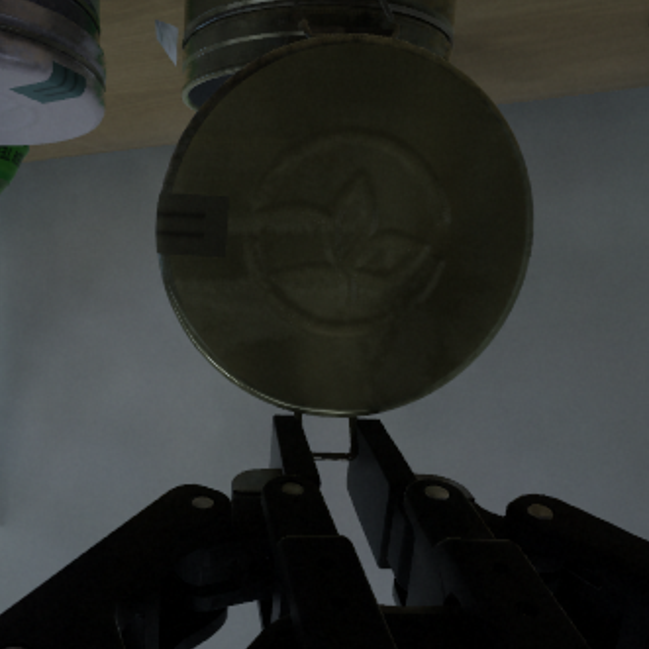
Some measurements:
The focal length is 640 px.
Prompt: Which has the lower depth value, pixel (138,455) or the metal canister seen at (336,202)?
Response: the metal canister seen at (336,202)

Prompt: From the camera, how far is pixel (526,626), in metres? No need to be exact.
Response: about 0.09 metres

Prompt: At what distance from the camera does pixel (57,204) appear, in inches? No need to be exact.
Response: about 41 inches

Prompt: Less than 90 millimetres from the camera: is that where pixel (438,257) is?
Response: no

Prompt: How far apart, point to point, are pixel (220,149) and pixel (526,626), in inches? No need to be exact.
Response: about 4 inches

